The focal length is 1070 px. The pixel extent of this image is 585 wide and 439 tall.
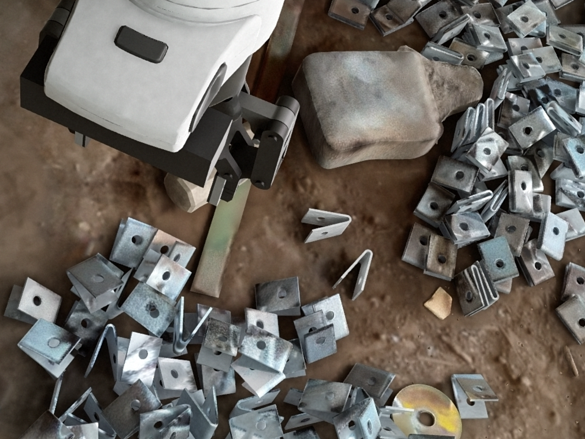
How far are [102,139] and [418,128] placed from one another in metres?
0.62

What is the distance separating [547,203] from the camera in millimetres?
1106

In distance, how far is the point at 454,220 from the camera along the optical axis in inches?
41.80

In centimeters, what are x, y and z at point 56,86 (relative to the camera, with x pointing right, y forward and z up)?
(-9.7, 44.2, 5.5)

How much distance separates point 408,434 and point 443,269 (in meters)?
0.17

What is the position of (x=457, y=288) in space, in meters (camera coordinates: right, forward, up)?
(0.161, 1.051, -0.067)

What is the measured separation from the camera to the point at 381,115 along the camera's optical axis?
1062mm

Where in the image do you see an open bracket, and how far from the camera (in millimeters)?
(370, 417), 904 millimeters

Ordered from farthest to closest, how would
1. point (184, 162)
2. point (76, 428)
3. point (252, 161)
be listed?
point (76, 428) → point (252, 161) → point (184, 162)

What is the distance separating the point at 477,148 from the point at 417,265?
5.43 inches

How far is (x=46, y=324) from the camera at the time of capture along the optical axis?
0.87m

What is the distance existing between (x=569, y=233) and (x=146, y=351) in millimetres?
463

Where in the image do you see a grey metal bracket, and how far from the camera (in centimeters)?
(338, 224), 101.8 centimeters

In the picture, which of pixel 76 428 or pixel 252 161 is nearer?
pixel 252 161

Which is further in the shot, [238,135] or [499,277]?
[499,277]

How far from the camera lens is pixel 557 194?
3.695 feet

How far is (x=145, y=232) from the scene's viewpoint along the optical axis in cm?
95.8

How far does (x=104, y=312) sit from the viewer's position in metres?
0.91

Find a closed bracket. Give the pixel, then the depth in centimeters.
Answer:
(554, 232), 109.7 centimeters

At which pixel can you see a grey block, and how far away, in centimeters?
(356,128), 104.8 centimeters

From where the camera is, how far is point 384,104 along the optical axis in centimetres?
106.9
